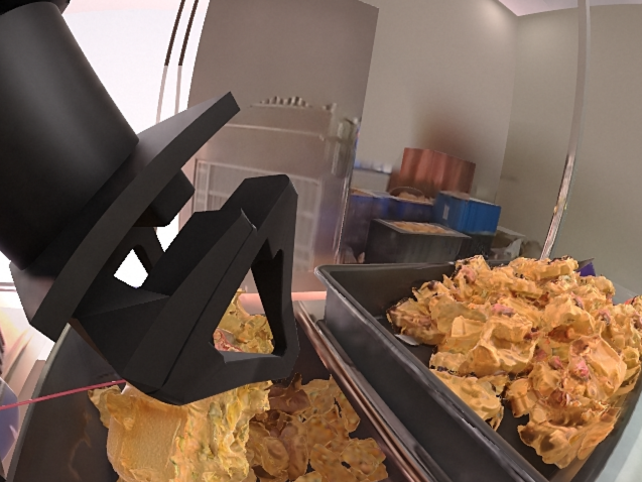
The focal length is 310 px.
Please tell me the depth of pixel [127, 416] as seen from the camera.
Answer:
~0.098 m
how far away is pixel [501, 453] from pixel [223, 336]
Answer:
~0.193 m
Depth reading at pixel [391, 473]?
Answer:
~0.448 m
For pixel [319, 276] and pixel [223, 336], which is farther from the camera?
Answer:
pixel [319, 276]
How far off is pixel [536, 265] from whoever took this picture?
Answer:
~0.434 m
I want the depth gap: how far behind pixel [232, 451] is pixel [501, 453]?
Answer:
~0.051 m
